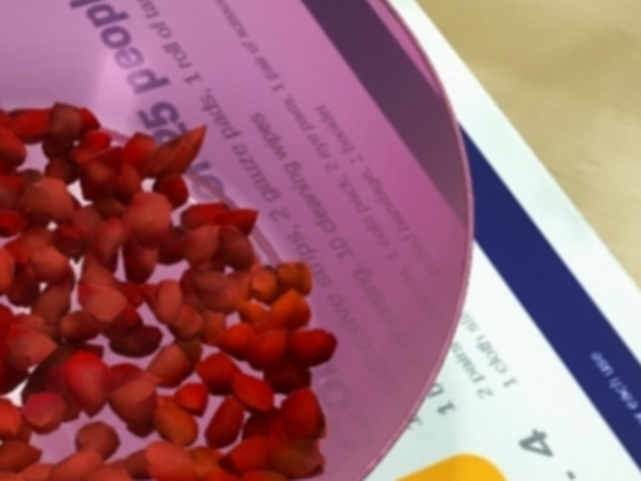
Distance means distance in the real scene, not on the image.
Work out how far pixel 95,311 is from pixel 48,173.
about 0.030 m

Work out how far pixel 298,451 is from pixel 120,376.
about 0.026 m

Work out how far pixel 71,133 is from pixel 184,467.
about 0.057 m

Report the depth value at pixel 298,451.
about 0.209 m

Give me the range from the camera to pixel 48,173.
about 0.235 m

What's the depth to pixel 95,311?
about 0.215 m

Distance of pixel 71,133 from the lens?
about 0.236 m

